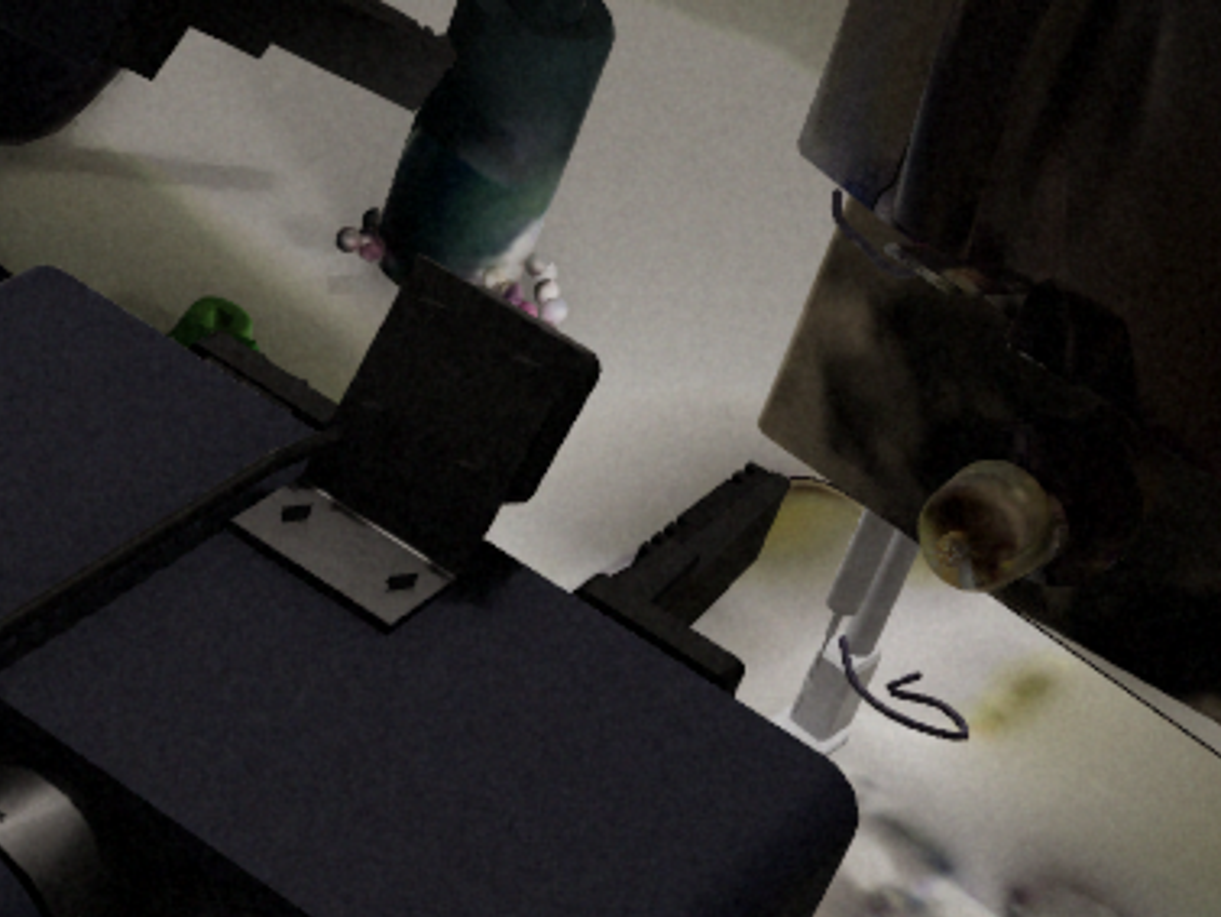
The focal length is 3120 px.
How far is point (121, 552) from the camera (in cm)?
40.2
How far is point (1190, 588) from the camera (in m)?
0.52
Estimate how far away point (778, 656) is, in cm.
67.8
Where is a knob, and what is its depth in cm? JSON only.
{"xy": [982, 545], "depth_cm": 49.1}
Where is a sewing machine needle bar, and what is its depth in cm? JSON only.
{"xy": [850, 584], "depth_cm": 61.3}
